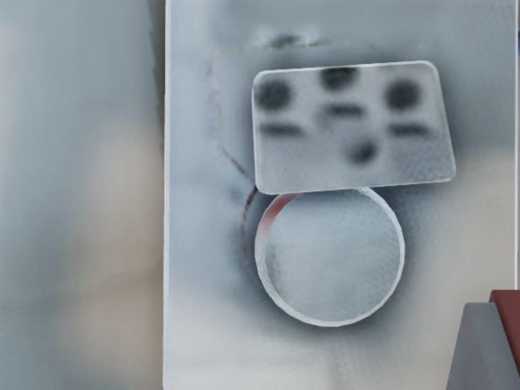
(1) side-to-side offset of the spot at (417, 112) from fingertips
Tell me briefly.
Solution: For the spot at (417, 112): 28 mm right.
(2) What is the depth gap between the gripper fingertips and the spot at (274, 388), along the approach direction only? Tell me briefly.
Solution: I'd say 33 mm.
(3) How far forward until the jaws are level with the spot at (225, 231)? Tell me briefly.
Solution: Roughly 49 mm ahead of the tips.
(4) would 90 mm of forward travel leave the gripper short of the spot at (417, 112)
Yes or no?
Solution: no
